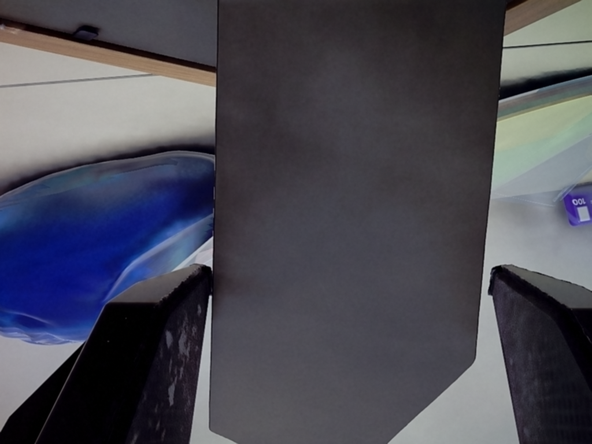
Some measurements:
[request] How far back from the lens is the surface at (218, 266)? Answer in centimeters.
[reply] 10.0 cm
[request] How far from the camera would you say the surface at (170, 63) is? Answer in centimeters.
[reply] 16.0 cm
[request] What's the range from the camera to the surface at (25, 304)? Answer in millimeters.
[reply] 369 mm
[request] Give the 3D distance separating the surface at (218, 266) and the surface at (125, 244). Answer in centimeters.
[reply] 26.5 cm
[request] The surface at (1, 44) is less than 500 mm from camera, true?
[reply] yes
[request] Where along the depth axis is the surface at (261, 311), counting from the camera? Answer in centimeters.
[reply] 10.4 cm
